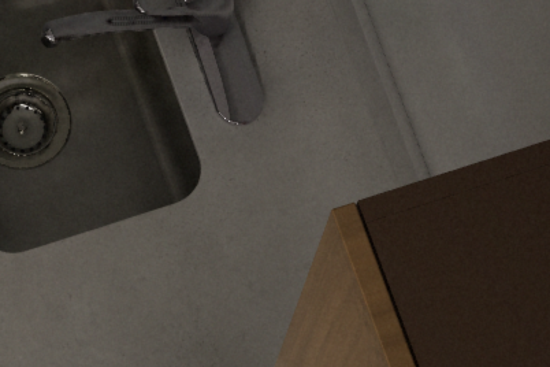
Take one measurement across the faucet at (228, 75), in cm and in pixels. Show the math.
Physical size ≈ 10.6 cm
Edge pixels: (215, 37), (246, 124)
Apparent size = √((246 − 215)² + (124 − 37)²) = 92 px
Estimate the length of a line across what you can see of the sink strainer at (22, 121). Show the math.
Physical size ≈ 7.7 cm
Edge pixels: (22, 90), (22, 155)
Apparent size = 155 − 90 = 65 px
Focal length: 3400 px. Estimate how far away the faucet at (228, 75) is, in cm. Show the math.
Distance from the camera = focal length × physical size ÷ apparent size = 3400 × 10.6 ÷ 92 = 391.7 cm
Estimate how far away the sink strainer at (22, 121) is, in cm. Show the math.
Distance from the camera = focal length × physical size ÷ apparent size = 3400 × 7.7 ÷ 65 = 402.8 cm
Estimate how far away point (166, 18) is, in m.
3.788
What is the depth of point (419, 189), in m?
2.516
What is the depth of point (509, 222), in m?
2.512
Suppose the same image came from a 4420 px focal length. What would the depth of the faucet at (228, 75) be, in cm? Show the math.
Distance from the camera = focal length × physical size ÷ apparent size = 4420 × 10.6 ÷ 92 = 509.3 cm
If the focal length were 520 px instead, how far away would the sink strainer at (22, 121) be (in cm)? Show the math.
Distance from the camera = focal length × physical size ÷ apparent size = 520 × 7.7 ÷ 65 = 61.6 cm
